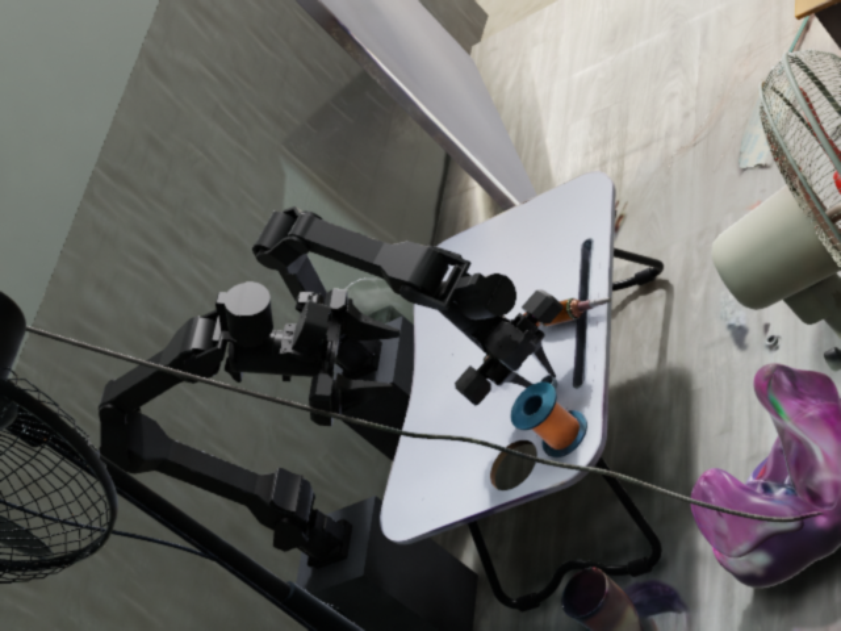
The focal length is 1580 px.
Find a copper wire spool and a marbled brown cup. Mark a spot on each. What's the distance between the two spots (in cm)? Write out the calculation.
Copper wire spool: pixel (528, 414), depth ≈ 213.9 cm
Marbled brown cup: pixel (590, 589), depth ≈ 220.9 cm
Gap in the image plane ≈ 26.6 cm
Depth gap = 220.9 − 213.9 = 7.0 cm
Total distance = √(gap in the image plane² + depth gap²) = √(26.6² + 7.0²) = 27.5 cm
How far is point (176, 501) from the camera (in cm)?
239.6
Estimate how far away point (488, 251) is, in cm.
254.9
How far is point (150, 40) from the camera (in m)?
2.684
